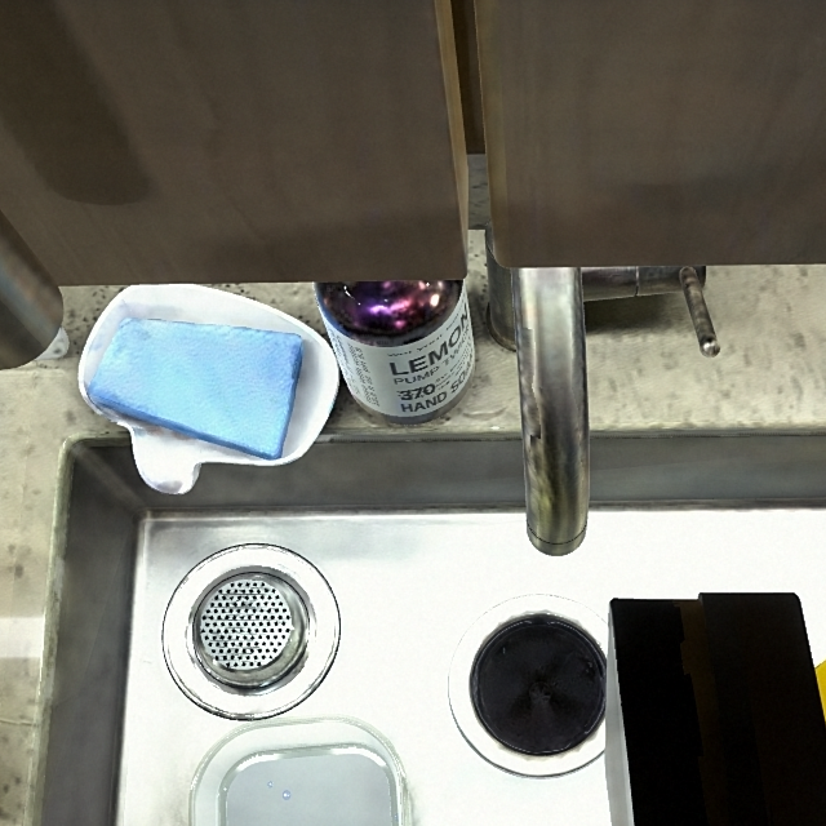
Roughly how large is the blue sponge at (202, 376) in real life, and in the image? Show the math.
Physical span: about 10.7 cm
Edges: (104, 353), (294, 399)
Span in the image = sqrt((294 - 104)^2 + (399 - 353)^2) = 195 px
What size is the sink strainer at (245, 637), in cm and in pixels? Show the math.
Physical span: about 11.5 cm
Edges: (186, 696), (316, 567)
Span in the image = sqrt((316 - 186)^2 + (696 - 567)^2) = 183 px
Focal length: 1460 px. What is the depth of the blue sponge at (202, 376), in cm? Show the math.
Depth = focal length * physical span / span in the image = 1460 * 10.7 / 195 = 80.1 cm
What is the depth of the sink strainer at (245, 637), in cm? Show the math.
Depth = focal length * physical span / span in the image = 1460 * 11.5 / 183 = 91.7 cm
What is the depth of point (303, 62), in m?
0.150
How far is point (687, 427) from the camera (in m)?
0.814
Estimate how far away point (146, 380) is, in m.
0.791
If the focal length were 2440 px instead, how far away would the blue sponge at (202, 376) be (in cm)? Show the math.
Depth = focal length * physical span / span in the image = 2440 * 10.7 / 195 = 133.9 cm
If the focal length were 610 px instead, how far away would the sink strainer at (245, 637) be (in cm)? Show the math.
Depth = focal length * physical span / span in the image = 610 * 11.5 / 183 = 38.3 cm
